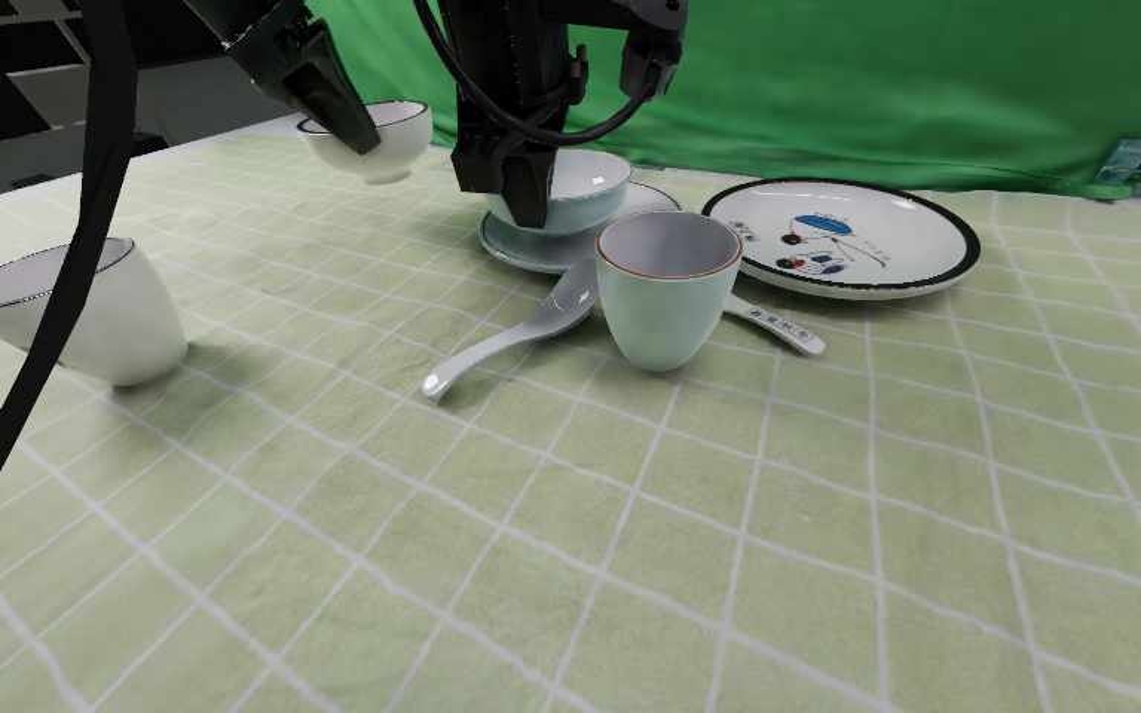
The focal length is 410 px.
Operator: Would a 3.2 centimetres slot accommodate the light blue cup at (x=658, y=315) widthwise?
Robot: no
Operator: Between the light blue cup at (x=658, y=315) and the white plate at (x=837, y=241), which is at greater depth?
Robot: the white plate
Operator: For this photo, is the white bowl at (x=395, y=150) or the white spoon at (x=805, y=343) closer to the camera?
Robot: the white spoon
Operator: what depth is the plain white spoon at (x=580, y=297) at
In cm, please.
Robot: about 28.3 centimetres
